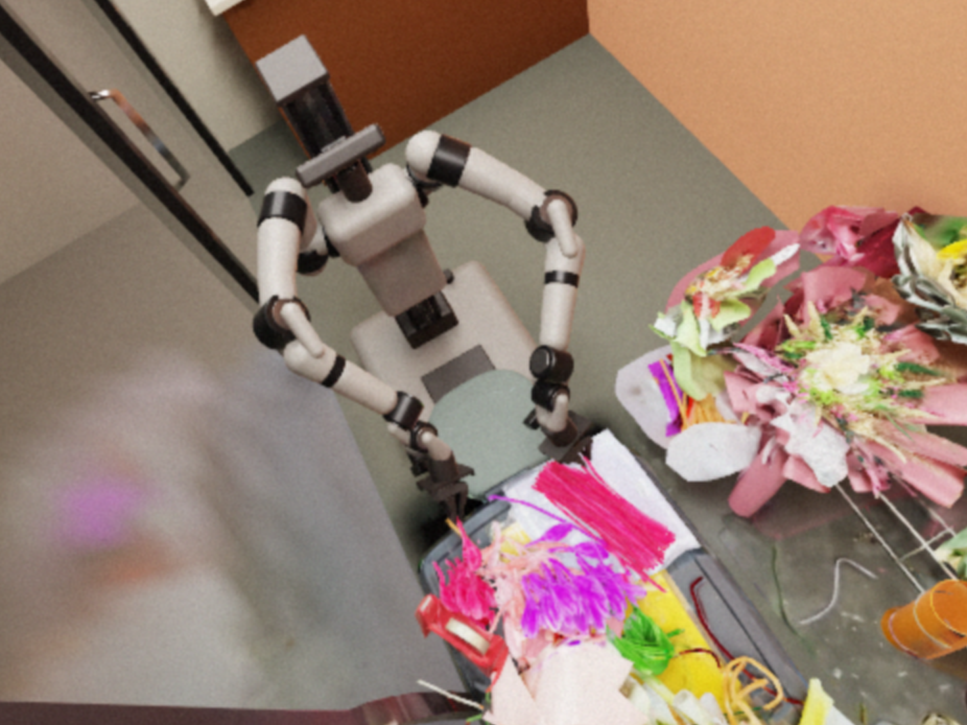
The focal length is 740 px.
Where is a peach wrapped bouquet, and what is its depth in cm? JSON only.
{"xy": [570, 718], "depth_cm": 124.5}
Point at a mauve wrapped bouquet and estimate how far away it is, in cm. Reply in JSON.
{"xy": [864, 353], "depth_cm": 148.5}
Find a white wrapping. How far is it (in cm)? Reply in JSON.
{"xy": [708, 449], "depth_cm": 176.5}
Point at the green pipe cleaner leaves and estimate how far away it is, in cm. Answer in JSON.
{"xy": [651, 645], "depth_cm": 138.6}
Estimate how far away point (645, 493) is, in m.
1.527
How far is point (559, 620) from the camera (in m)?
1.344
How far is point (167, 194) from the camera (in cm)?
162.9
